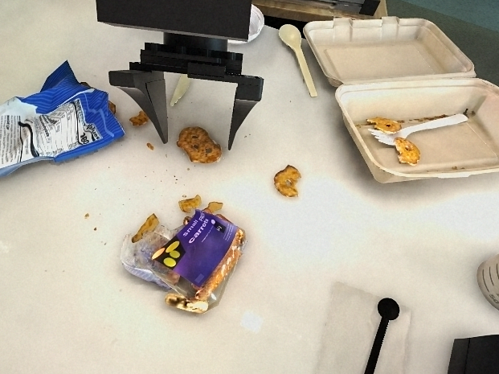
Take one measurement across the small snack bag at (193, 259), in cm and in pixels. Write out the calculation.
Physical size ≈ 10.1 cm
Edges: (143, 236), (231, 277)
Size in the image = √((231 − 143)² + (277 − 236)²) = 97 px
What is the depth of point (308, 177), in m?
0.368
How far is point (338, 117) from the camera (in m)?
0.417
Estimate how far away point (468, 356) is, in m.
0.264
